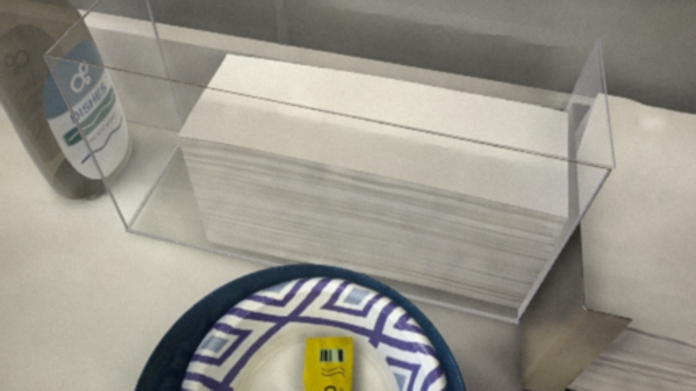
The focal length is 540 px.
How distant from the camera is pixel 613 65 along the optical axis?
14.41 inches

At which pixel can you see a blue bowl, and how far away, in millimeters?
(154, 376), 293 millimeters

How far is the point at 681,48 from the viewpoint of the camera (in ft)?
1.14

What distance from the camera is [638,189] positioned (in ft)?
1.15

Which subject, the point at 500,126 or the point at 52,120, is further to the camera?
the point at 52,120

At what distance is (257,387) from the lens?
0.34 meters

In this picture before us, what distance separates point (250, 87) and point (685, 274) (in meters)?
0.29

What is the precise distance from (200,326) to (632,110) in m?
0.30

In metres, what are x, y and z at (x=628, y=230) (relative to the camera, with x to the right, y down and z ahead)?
(0.175, 0.022, 0.337)

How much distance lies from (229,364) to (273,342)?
0.03 m

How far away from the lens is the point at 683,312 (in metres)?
0.30

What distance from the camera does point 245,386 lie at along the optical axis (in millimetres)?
336

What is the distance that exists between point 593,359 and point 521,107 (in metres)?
0.16

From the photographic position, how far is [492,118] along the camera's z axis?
1.144 feet

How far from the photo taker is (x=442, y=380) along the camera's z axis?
29.7 centimetres

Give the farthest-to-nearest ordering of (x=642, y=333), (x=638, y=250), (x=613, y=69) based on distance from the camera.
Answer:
1. (x=613, y=69)
2. (x=638, y=250)
3. (x=642, y=333)

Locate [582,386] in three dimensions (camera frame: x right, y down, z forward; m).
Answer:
(0.149, 0.121, 0.344)
